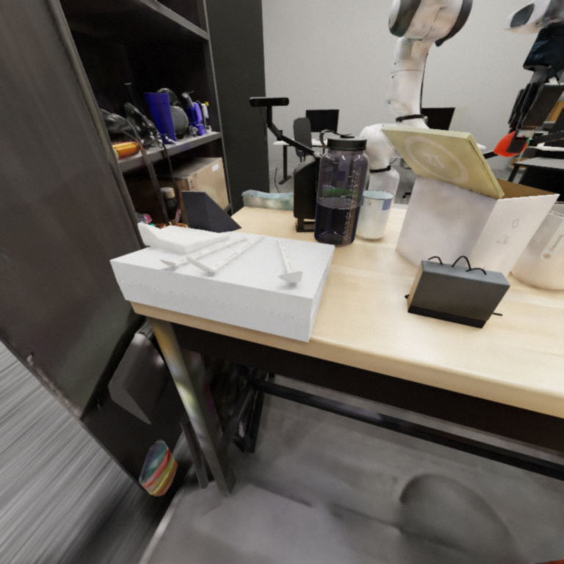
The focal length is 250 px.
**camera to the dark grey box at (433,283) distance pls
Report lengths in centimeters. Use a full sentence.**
The dark grey box at (433,283) has a depth from the camera of 33.4 centimeters.

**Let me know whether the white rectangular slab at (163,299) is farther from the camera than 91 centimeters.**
Nope.

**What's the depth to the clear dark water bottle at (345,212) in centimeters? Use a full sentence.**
Judging by eye, the clear dark water bottle at (345,212) is 49.2 centimeters from the camera.

